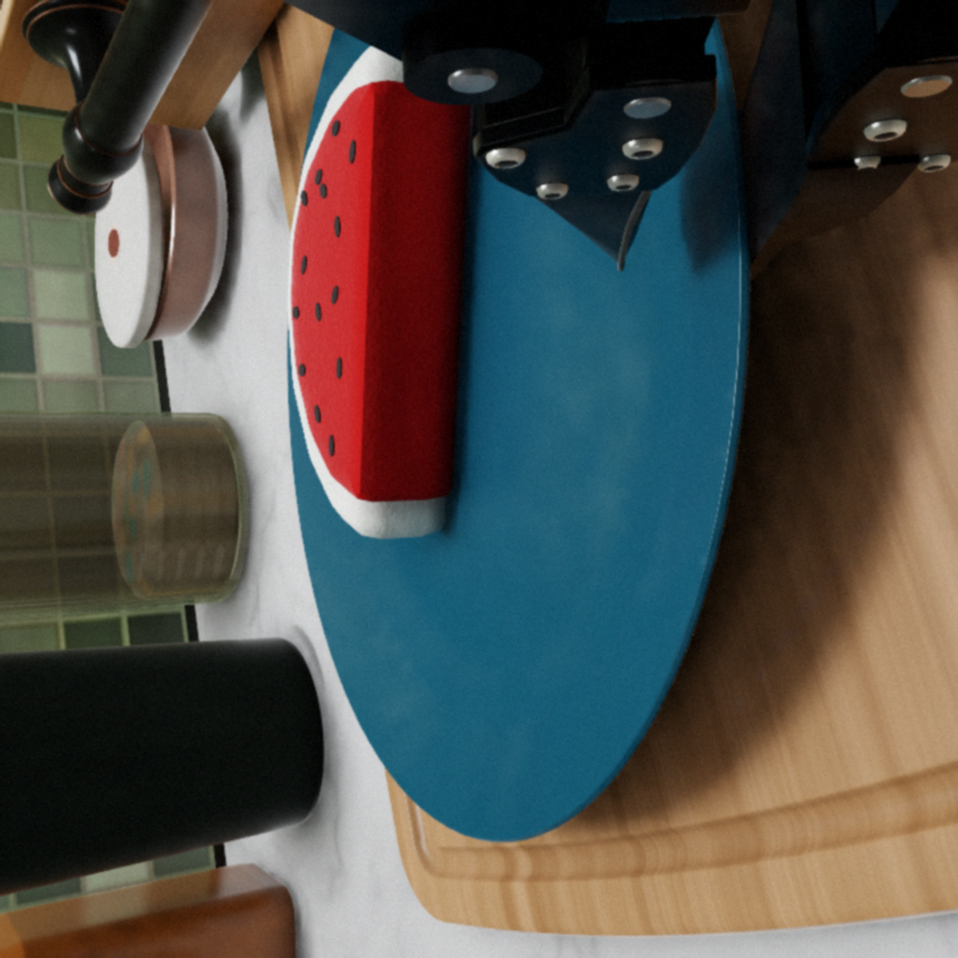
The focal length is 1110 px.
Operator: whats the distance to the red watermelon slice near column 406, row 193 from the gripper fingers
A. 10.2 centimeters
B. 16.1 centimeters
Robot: A
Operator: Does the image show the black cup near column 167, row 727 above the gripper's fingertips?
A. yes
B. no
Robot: B
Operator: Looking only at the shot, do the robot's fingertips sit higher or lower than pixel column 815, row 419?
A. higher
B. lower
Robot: A
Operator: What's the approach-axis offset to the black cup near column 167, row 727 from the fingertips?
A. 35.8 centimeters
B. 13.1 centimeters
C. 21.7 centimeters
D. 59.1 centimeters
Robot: C
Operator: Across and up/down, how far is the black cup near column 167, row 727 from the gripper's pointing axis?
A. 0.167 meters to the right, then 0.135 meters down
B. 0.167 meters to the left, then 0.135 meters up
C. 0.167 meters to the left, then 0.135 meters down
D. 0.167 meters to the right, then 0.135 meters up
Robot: C
